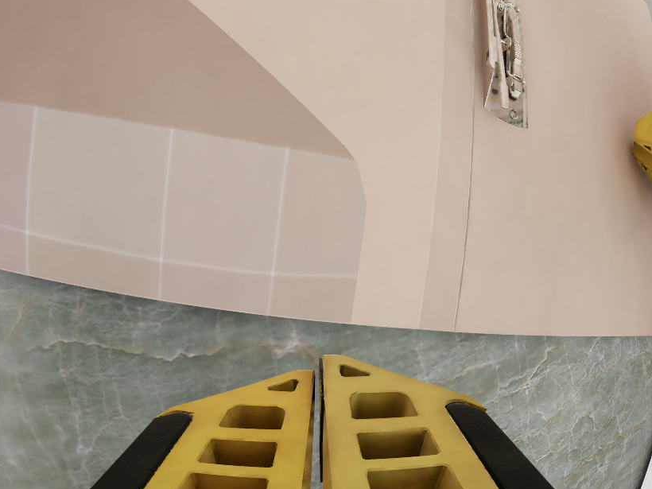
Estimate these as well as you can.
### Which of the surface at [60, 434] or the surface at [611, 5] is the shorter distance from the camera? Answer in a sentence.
The surface at [60, 434] sits closer.

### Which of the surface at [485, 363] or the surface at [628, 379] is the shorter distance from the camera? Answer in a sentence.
The surface at [485, 363] sits closer.

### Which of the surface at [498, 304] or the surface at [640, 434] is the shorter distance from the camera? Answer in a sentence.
The surface at [498, 304] sits closer.

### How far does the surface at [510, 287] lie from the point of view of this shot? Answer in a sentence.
The surface at [510, 287] sits about 191 mm away.

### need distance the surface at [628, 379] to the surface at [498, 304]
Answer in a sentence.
They're about 149 mm apart.

